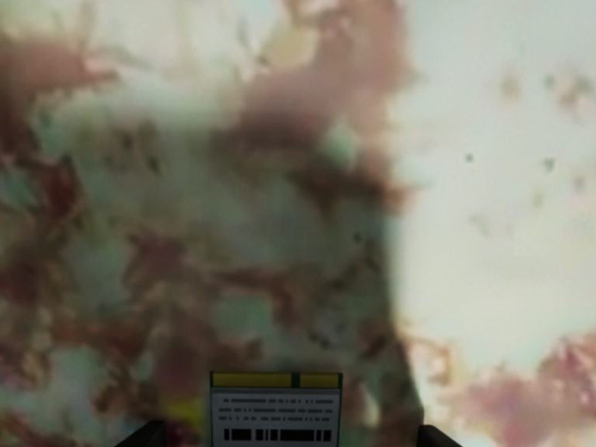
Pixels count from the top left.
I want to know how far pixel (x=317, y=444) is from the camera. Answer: 10.7 centimetres
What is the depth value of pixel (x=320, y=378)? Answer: 10.4 centimetres
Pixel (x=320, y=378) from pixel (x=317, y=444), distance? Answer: 1.5 centimetres
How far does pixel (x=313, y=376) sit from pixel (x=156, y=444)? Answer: 3.3 centimetres
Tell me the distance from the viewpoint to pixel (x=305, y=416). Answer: 10.5 centimetres
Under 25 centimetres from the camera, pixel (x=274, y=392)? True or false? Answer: True
